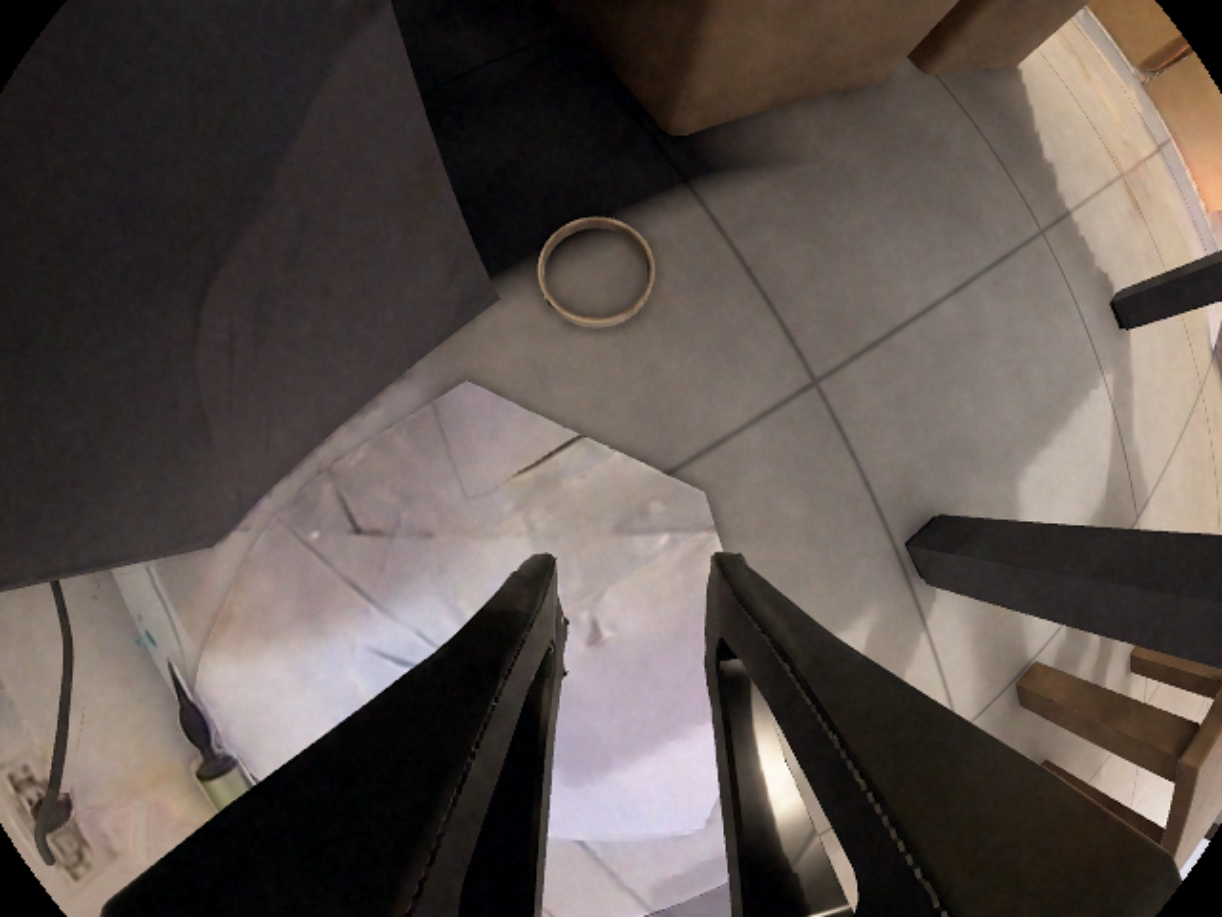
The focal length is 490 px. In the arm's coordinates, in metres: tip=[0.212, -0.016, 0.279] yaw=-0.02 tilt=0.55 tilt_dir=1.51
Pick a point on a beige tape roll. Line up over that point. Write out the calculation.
Beige tape roll: at (629, 232)
Where the gripper would land: (607, 504)
Offset right in the picture ≈ 0.015 m
Offset up in the picture ≈ 0.204 m
Picture right, in the arm's axes = (cos(yaw), sin(yaw)) = (cos(-0.02), sin(-0.02)) = (1.000, -0.020)
Picture up, in the arm's axes = (-sin(yaw), cos(yaw)) = (0.020, 1.000)
Move = offset right · picture right + offset up · picture up = 0.015 · (1.000, -0.020) + 0.204 · (0.020, 1.000) = (0.019, 0.204) m
Goal = tip + move = (0.212, -0.016) + (0.019, 0.204) = (0.231, 0.188) m
Length of the move = √(0.019² + 0.204²) = 0.205 m
Lined up before moving (within 0.02 m)? 0.205 ≥ 0.02, so no
